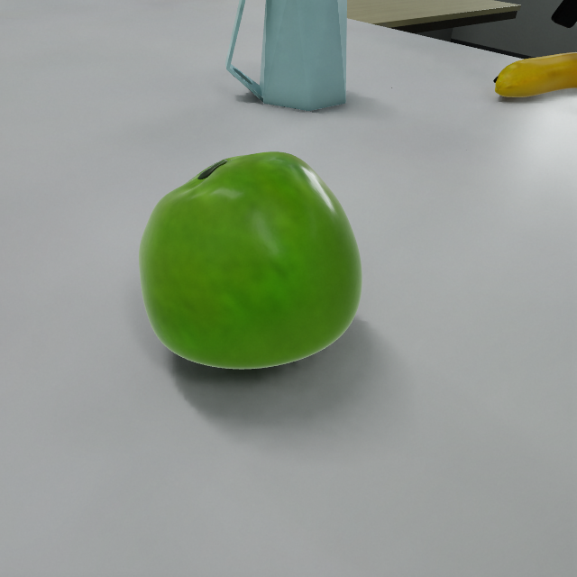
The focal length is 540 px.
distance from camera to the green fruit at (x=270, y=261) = 163 millimeters
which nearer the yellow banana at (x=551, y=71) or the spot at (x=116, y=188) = the spot at (x=116, y=188)
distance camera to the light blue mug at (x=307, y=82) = 453 millimeters
